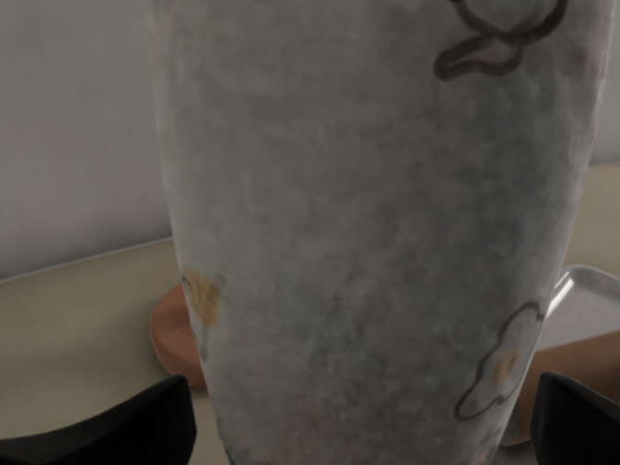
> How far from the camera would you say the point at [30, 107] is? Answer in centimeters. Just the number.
37.4
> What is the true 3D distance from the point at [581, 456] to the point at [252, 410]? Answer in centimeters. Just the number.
7.6
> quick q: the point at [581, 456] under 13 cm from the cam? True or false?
true
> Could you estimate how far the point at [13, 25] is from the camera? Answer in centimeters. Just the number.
33.5
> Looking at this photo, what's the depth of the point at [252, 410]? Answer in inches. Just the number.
3.0
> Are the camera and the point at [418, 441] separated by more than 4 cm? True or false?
true
